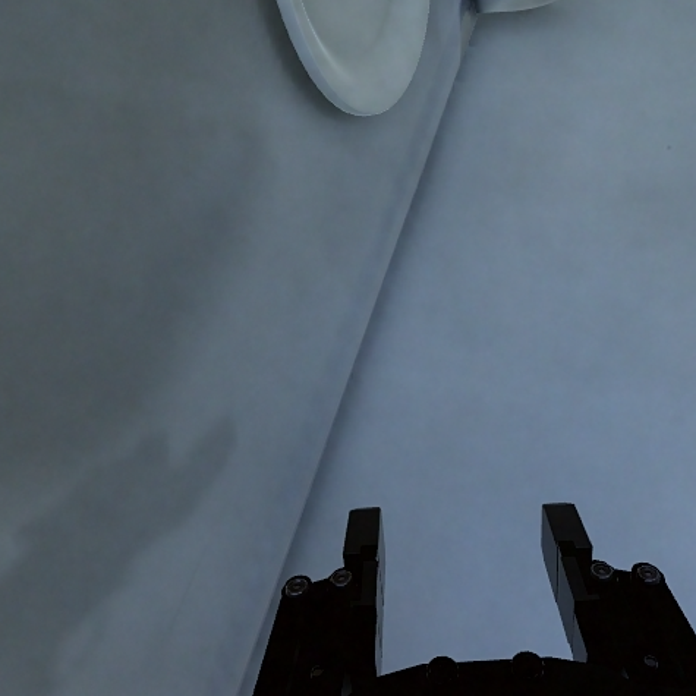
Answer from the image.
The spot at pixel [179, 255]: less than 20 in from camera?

yes

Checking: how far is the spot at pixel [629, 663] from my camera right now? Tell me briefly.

The depth is 5 in.

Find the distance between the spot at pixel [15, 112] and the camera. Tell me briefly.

Its depth is about 9 in.

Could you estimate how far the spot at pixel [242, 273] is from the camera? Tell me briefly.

Roughly 14 in.

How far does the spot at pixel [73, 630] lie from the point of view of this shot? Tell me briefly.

Approximately 11 in.

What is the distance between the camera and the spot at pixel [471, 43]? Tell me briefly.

Approximately 25 in.

